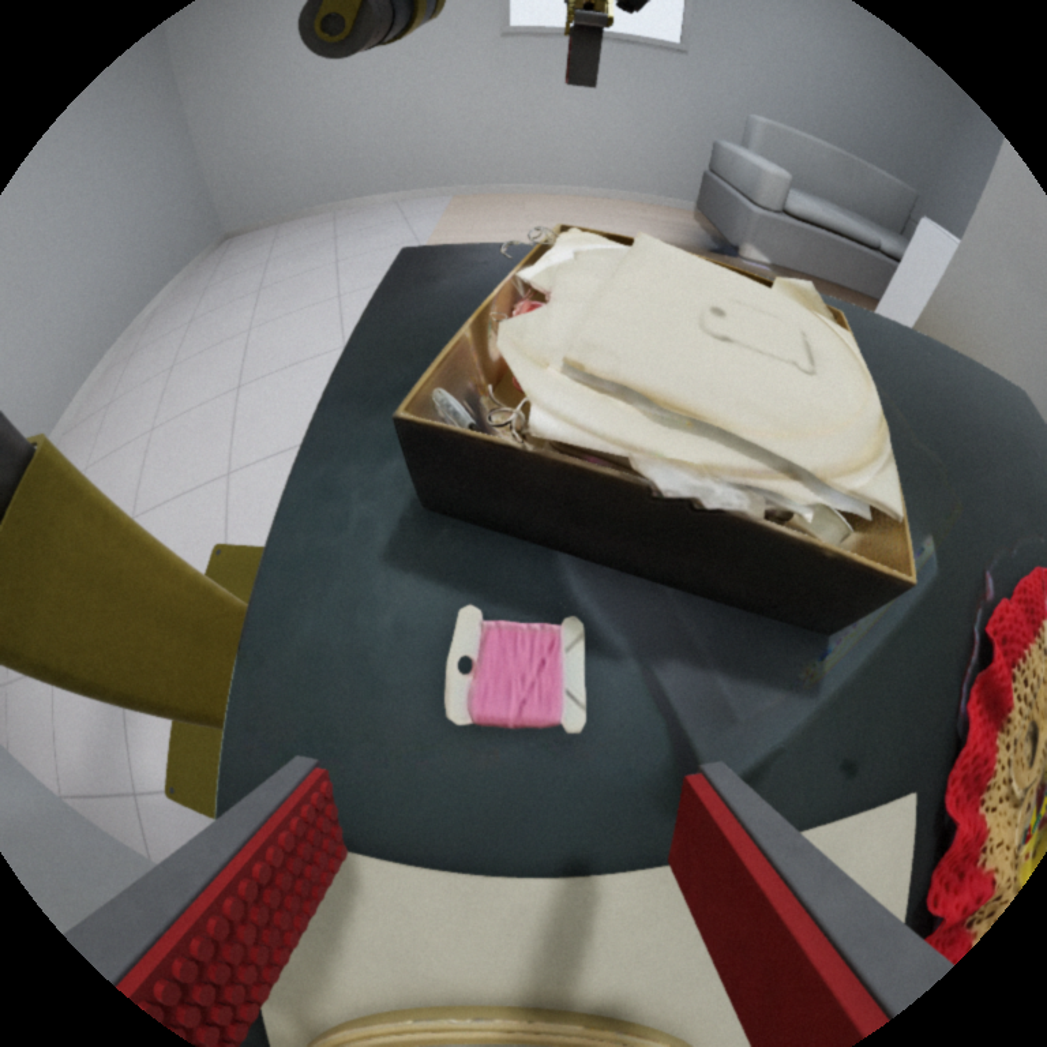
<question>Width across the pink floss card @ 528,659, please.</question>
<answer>4.2 centimetres or so.</answer>
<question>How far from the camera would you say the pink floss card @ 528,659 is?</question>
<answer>Close to 12.2 centimetres.</answer>
